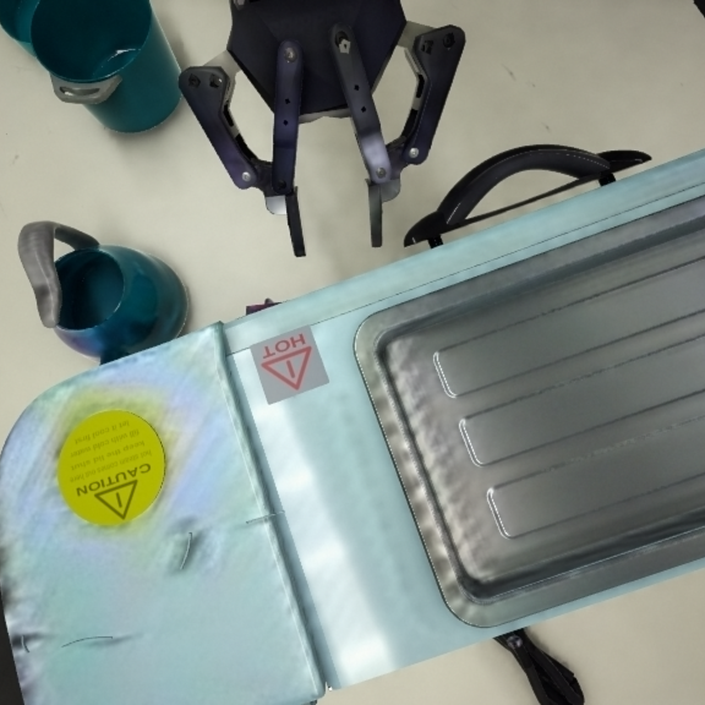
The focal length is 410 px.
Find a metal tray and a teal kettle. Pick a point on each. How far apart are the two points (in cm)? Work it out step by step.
Metal tray: pixel (563, 411), depth ~ 19.6 cm
Teal kettle: pixel (140, 293), depth ~ 35.9 cm
Offset in the image plane ~ 28.6 cm
Depth offset = 35.9 - 19.6 = 16.3 cm
Distance = sqrt(offset in the image plane**2 + depth offset**2) = sqrt(28.6**2 + 16.3**2) = 32.9 cm
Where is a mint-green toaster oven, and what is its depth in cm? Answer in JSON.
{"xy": [159, 562], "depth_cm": 18.9}
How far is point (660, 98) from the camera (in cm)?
41.0
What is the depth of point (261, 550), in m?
0.186
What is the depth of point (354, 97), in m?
0.196
